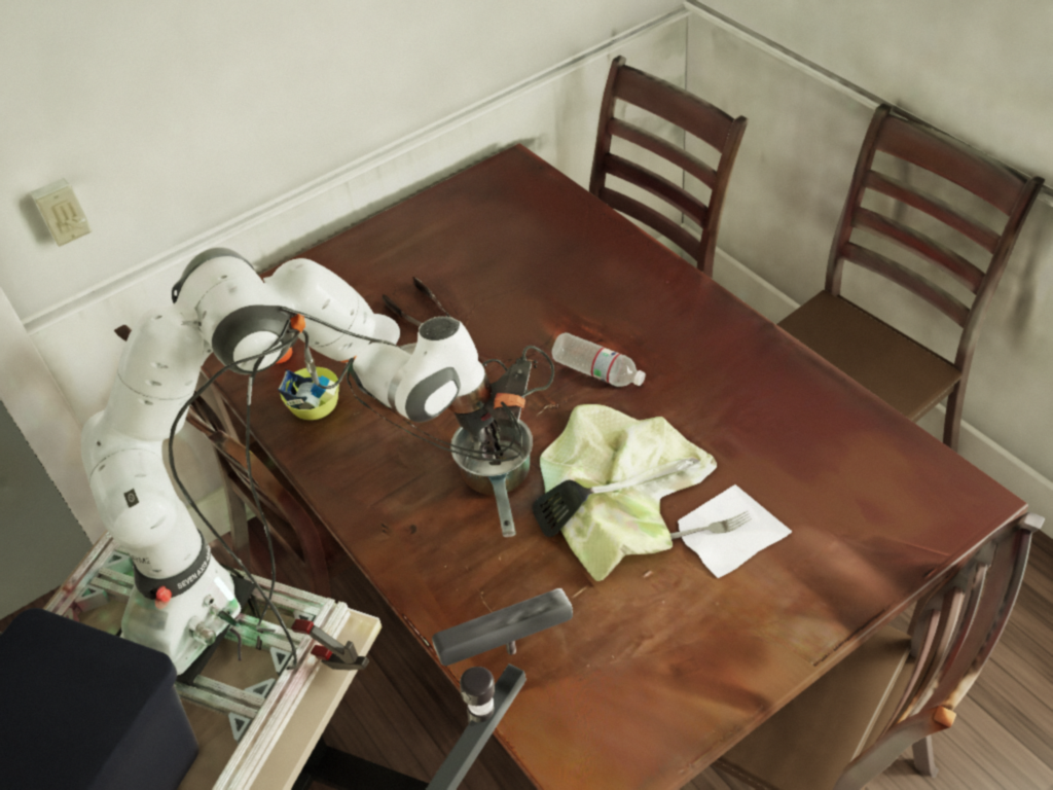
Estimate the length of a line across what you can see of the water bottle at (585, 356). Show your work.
Real size ≈ 17.9 cm
Edge pixels: (554, 344), (634, 376)
Size in the image = sqrt((634 - 554)^2 + (376 - 344)^2) = 86 px
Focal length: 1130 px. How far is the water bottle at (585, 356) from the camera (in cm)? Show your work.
Depth = focal length * real size / size in the image = 1130 * 17.9 / 86 = 235.2 cm
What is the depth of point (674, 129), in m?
3.25
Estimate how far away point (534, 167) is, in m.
2.81
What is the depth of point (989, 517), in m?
2.02
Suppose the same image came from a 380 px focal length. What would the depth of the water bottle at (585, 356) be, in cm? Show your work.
Depth = focal length * real size / size in the image = 380 * 17.9 / 86 = 79.1 cm
